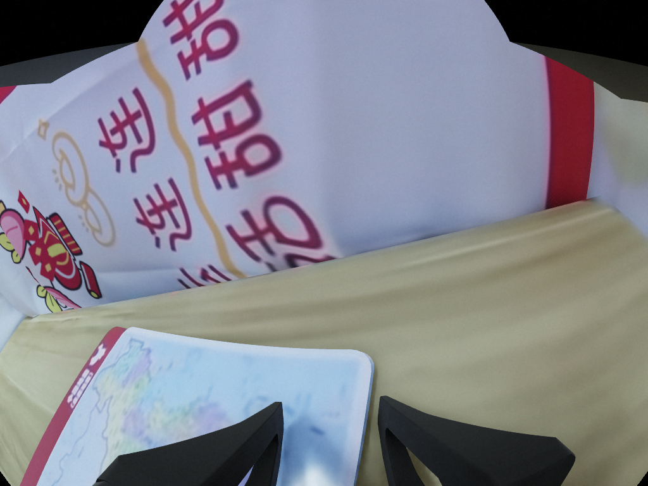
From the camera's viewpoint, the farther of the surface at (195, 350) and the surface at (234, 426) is the surface at (195, 350).
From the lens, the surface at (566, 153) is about sixteen centimetres away.
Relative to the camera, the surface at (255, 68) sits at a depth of fourteen centimetres.
